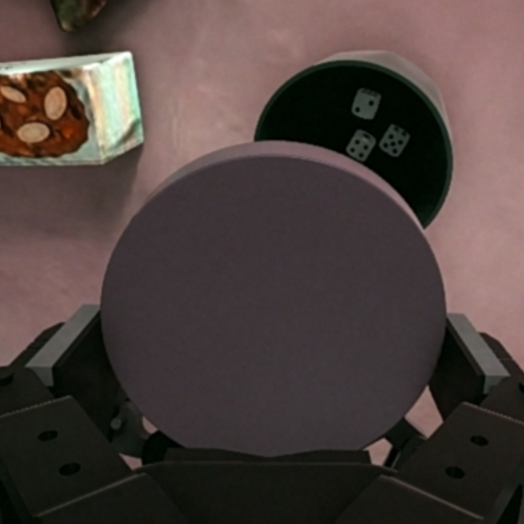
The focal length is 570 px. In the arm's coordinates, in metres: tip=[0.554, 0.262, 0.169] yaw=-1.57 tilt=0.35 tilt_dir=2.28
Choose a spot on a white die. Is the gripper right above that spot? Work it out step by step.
White die: pixel (360, 150)
Going straight down, the gripper lands at: (367, 159)
Offset right in the image ≈ -0.003 m
Offset up in the image ≈ 0.007 m
Image right, in the arm's axes = (cos(yaw), sin(yaw)) = (cos(-1.57), sin(-1.57)) = (0.001, -1.000)
Image up, in the arm's axes = (-sin(yaw), cos(yaw)) = (1.000, 0.001)
Move = offset right · image right + offset up · image up = -0.003 · (0.001, -1.000) + 0.007 · (1.000, 0.001) = (0.007, 0.003) m
Target = tip + move = (0.554, 0.262) + (0.007, 0.003) = (0.561, 0.265) m
Distance to move = √(0.007² + 0.003²) = 0.008 m
Lined up (within 0.02 m)? 0.008 < 0.02, so yes
